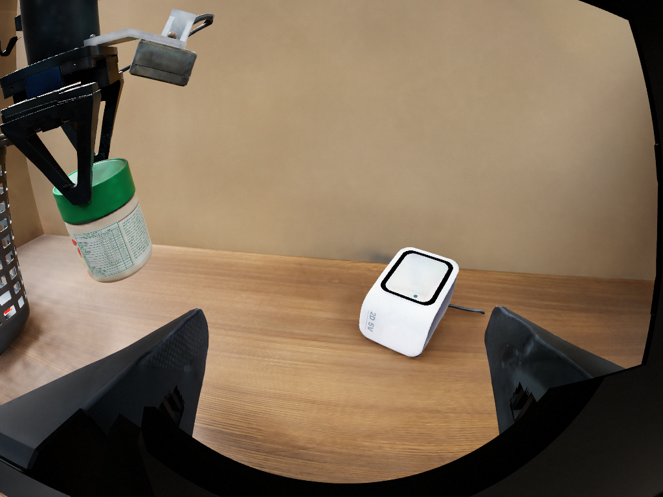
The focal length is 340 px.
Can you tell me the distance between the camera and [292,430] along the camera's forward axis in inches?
11.24

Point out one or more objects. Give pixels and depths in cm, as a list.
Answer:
- white electronic gadget (410, 315): 37.5 cm
- jar (115, 252): 22.2 cm

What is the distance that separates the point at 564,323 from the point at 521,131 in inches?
12.71

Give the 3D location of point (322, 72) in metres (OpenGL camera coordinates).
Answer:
(-0.014, 0.276, -0.483)

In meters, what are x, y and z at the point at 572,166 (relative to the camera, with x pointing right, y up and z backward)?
(0.437, 0.149, -0.496)

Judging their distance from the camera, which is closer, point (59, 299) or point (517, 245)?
point (59, 299)

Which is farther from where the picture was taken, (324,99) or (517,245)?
(517,245)

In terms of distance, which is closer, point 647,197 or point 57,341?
point 57,341

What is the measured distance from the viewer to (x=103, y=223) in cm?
20.8

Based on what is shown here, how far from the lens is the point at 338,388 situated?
339 millimetres

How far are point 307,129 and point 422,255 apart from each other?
273 millimetres

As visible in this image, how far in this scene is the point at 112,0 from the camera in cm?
43.0

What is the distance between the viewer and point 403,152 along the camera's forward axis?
52.7cm

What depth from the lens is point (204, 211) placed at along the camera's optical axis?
1.990 ft

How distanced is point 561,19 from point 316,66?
1.427 feet

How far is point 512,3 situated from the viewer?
0.39 metres

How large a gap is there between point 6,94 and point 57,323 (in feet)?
1.30

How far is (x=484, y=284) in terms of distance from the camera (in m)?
0.55
